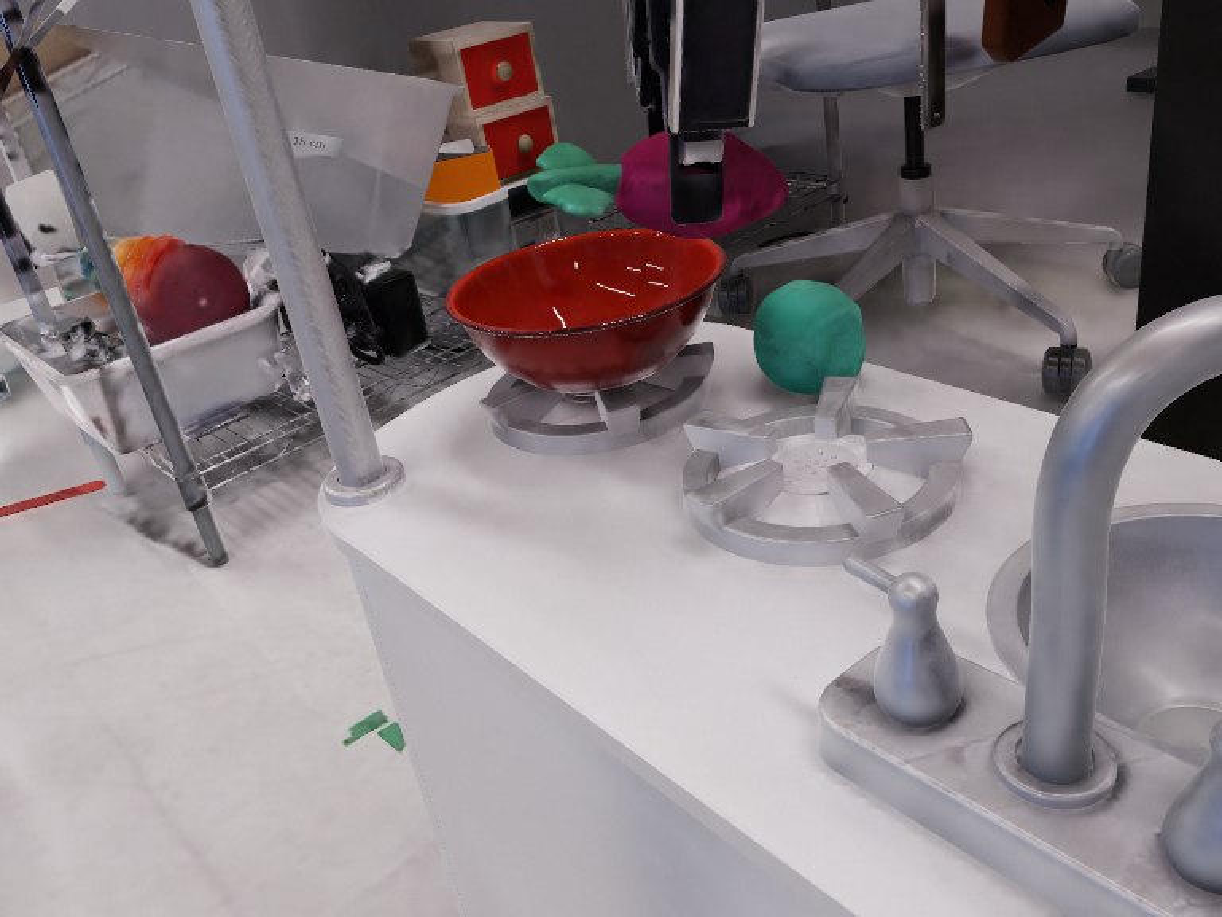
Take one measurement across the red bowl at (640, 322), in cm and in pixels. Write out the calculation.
Actual size ≈ 13.1 cm
Opposite edges: (468, 332), (712, 292)
Apparent size = sqrt((712 - 468)^2 + (332 - 292)^2) = 247 px
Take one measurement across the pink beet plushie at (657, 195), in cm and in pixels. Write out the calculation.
Actual size ≈ 4.3 cm
Opposite edges: (657, 132), (657, 232)
Apparent size = 232 - 132 = 100 px
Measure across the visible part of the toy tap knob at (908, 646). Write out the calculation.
Actual size ≈ 5.0 cm
Opposite edges: (891, 574), (927, 725)
Apparent size = sqrt((927 - 891)^2 + (725 - 574)^2) = 155 px
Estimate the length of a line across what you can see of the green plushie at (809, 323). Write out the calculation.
Actual size ≈ 6.4 cm
Opposite edges: (809, 280), (809, 394)
Apparent size = 394 - 280 = 114 px
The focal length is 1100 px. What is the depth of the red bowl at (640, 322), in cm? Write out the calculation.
Distance from the camera = focal length * actual size / apparent size = 1100 * 13.1 / 247 = 58.3 cm
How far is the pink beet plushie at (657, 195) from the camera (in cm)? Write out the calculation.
Distance from the camera = focal length * actual size / apparent size = 1100 * 4.3 / 100 = 47.3 cm
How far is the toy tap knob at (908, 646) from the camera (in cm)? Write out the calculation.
Distance from the camera = focal length * actual size / apparent size = 1100 * 5.0 / 155 = 35.5 cm
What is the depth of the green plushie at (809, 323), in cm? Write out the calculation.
Distance from the camera = focal length * actual size / apparent size = 1100 * 6.4 / 114 = 61.8 cm
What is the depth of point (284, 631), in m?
1.267
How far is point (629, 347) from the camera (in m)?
0.564
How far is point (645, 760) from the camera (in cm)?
39.1
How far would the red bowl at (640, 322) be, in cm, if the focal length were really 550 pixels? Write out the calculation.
Distance from the camera = focal length * actual size / apparent size = 550 * 13.1 / 247 = 29.2 cm
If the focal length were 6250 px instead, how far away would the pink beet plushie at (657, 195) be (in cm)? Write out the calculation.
Distance from the camera = focal length * actual size / apparent size = 6250 * 4.3 / 100 = 268.8 cm
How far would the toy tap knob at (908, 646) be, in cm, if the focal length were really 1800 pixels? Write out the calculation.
Distance from the camera = focal length * actual size / apparent size = 1800 * 5.0 / 155 = 58.1 cm
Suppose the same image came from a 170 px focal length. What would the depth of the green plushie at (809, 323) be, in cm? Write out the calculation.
Distance from the camera = focal length * actual size / apparent size = 170 * 6.4 / 114 = 9.5 cm
